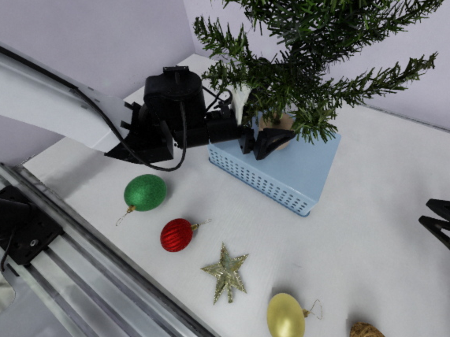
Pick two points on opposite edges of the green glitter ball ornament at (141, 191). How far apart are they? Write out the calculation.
Real size ~ 7.3 cm
Edge pixels: (138, 176), (146, 210)
Size in the image = sqrt((146 - 138)**2 + (210 - 176)**2) = 35 px
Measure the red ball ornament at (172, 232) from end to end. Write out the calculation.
Real size ~ 5.6 cm
Edge pixels: (163, 227), (189, 241)
Size in the image = sqrt((189 - 163)**2 + (241 - 227)**2) = 30 px
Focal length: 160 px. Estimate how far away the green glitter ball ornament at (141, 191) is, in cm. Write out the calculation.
Depth = focal length * real size / size in the image = 160 * 7.3 / 35 = 33.4 cm
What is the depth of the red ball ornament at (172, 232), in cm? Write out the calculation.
Depth = focal length * real size / size in the image = 160 * 5.6 / 30 = 29.9 cm
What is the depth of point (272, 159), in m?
0.33
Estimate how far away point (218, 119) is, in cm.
25.7
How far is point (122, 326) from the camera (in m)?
0.25
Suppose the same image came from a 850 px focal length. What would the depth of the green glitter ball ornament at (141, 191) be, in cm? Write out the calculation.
Depth = focal length * real size / size in the image = 850 * 7.3 / 35 = 177.3 cm
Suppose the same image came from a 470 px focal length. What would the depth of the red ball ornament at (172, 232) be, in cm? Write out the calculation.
Depth = focal length * real size / size in the image = 470 * 5.6 / 30 = 87.7 cm
